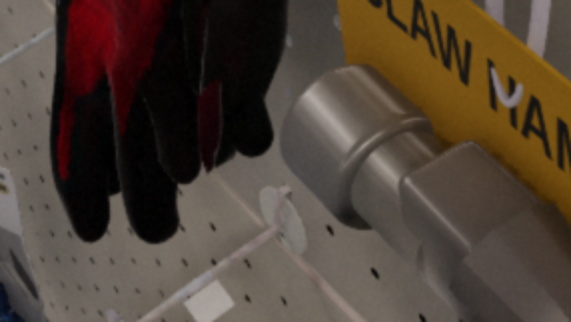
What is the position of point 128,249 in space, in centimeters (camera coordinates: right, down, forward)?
(-9.3, 5.2, 77.1)

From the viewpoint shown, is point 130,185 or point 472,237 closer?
point 472,237

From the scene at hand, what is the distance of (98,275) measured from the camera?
85.0 cm

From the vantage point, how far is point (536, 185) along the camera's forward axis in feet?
0.822

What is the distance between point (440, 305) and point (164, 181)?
0.131 m

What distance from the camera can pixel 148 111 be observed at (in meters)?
0.393

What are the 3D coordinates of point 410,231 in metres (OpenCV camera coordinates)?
(0.026, 0.015, 0.264)

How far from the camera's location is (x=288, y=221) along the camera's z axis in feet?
1.840

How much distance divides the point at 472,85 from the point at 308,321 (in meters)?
0.357

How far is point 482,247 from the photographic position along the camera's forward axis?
0.789ft

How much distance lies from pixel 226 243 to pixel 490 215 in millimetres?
398

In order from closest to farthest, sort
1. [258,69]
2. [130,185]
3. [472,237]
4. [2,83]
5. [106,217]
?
1. [472,237]
2. [258,69]
3. [130,185]
4. [106,217]
5. [2,83]

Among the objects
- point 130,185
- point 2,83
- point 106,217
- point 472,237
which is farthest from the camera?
point 2,83

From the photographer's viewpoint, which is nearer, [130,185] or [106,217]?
[130,185]

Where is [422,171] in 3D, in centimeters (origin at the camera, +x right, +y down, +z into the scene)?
(2.8, 0.2, 25.6)

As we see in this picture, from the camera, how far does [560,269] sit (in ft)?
0.775

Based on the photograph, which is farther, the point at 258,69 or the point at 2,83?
the point at 2,83

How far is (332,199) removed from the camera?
280mm

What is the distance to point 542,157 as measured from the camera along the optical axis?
242 millimetres

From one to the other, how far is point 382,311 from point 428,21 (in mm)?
290

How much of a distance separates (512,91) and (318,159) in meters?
0.057

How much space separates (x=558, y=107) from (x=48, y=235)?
2.358ft

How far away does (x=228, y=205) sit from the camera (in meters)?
0.612
